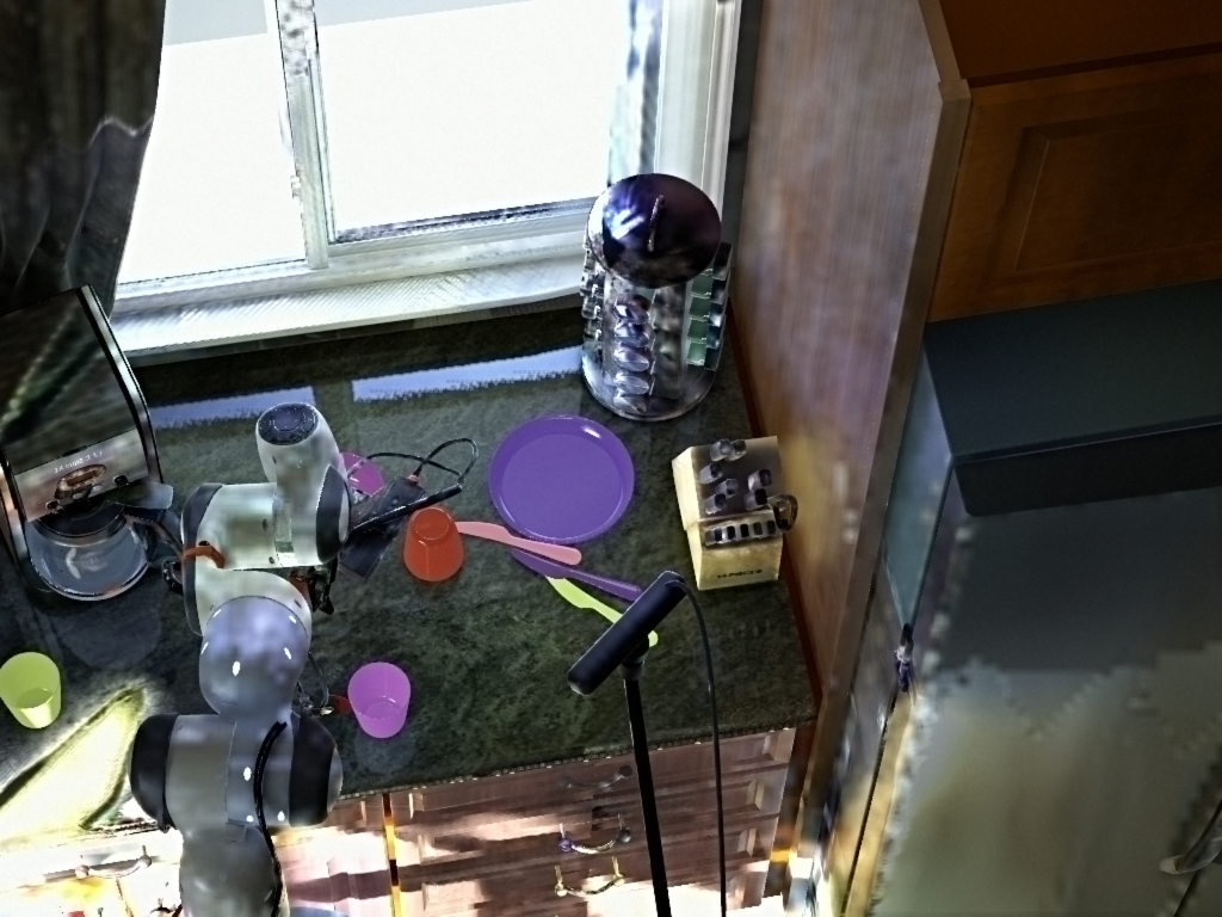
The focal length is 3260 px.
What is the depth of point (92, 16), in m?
3.550
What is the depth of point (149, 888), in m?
4.218
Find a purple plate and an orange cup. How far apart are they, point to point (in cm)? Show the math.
Purple plate: pixel (585, 497), depth ≈ 418.1 cm
Orange cup: pixel (438, 547), depth ≈ 406.2 cm
Gap in the image plane ≈ 19.2 cm
Depth gap = 418.1 - 406.2 = 11.9 cm
Distance = √(gap in the image plane² + depth gap²) = √(19.2² + 11.9²) = 22.6 cm
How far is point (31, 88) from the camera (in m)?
3.629
